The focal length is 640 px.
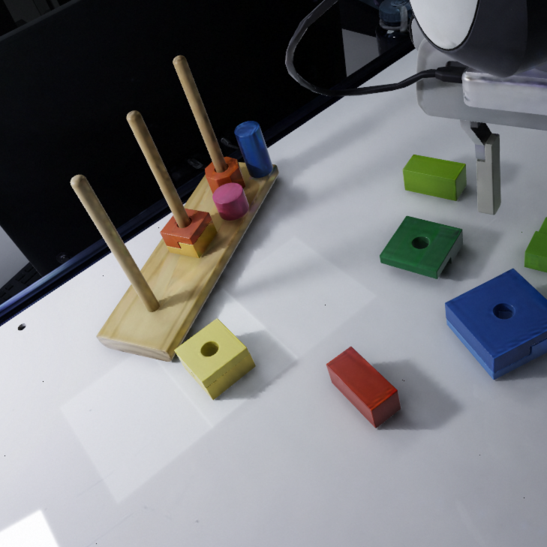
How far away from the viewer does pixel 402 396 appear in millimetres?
531

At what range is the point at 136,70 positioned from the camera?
803 mm

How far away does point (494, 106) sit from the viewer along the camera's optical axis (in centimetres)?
45.0

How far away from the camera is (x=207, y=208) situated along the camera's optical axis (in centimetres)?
73.2

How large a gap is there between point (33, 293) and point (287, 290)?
0.32 m

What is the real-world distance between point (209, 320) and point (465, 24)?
414 mm

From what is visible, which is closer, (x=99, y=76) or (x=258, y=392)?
(x=258, y=392)

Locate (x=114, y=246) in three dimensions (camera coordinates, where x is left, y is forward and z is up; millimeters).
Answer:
(143, 575, 24)

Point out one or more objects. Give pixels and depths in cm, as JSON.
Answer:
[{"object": "blue square block", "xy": [542, 324], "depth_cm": 50.9}, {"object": "orange block", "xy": [170, 229], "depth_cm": 67.4}, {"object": "red block", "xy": [350, 380], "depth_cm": 51.9}, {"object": "wooden stand", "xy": [157, 290], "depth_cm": 66.1}, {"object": "light green block", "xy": [443, 180], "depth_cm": 65.8}, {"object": "dark green square block", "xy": [425, 242], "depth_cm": 62.4}]

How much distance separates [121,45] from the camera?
2.556 feet

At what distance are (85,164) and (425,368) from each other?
1.718 ft

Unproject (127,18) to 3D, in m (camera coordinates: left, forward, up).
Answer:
(0.176, 0.769, 0.306)

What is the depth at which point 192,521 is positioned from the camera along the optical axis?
0.50m

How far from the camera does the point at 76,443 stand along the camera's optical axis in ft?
1.91

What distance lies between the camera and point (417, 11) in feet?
1.05

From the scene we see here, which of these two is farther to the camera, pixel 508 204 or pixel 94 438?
pixel 508 204

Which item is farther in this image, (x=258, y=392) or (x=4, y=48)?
(x=4, y=48)

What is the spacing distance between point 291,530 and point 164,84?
22.98 inches
